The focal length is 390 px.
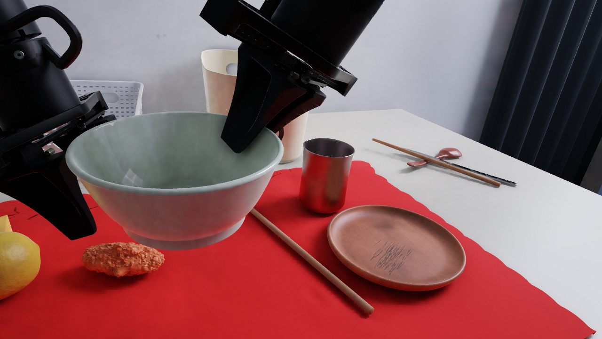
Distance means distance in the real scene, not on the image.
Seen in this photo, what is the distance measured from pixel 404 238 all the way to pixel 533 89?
3.520 feet

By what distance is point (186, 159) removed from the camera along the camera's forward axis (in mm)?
300

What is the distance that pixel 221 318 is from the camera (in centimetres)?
32.6

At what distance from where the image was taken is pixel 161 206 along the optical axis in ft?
0.639

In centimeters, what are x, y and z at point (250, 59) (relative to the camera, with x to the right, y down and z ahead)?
(-3.4, -7.5, 26.1)

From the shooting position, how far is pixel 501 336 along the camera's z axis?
340 mm

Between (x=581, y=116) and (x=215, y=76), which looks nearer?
(x=215, y=76)

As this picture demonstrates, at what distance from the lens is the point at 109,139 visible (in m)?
0.263

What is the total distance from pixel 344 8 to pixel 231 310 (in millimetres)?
257

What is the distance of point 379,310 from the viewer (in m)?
0.356

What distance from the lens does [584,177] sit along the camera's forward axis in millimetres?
1715

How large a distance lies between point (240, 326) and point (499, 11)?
3.716 ft

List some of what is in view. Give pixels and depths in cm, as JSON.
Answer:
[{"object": "brown wooden plate", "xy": [432, 248], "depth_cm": 43.9}, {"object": "brown chopstick", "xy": [334, 279], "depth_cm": 37.6}, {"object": "metal cup", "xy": [329, 155], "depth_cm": 52.5}, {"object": "white basket", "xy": [92, 89], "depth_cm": 66.2}, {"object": "light green bowl", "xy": [162, 157], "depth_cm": 29.3}]

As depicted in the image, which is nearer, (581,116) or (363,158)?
(363,158)

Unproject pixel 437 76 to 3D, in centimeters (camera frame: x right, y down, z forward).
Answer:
(38.0, -25.9, 107.6)

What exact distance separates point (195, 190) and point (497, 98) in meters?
1.248

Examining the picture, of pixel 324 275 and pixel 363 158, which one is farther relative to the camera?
pixel 363 158

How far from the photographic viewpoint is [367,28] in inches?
35.63
